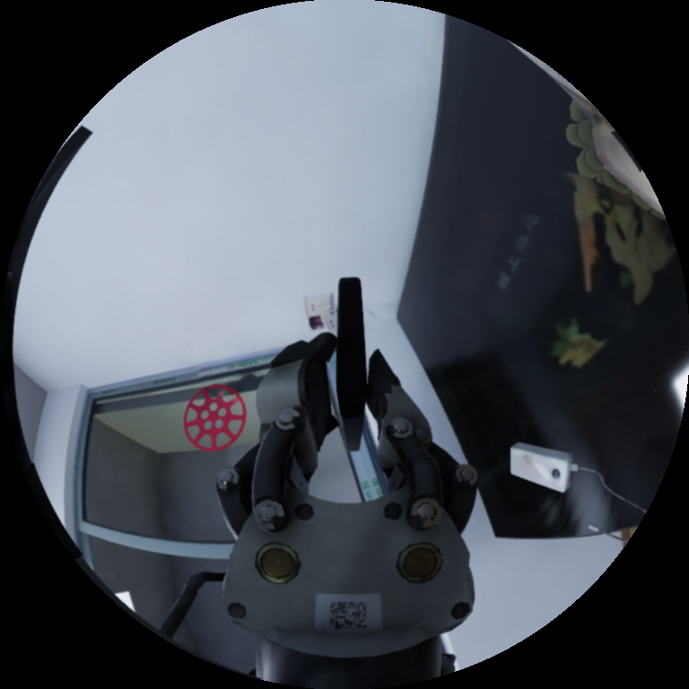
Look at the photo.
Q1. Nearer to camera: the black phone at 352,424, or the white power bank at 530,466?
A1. black phone

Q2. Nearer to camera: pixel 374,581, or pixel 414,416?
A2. pixel 374,581

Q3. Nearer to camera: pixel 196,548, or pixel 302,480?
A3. pixel 302,480

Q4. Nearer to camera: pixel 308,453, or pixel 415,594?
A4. pixel 415,594

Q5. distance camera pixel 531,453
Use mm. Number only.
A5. 318

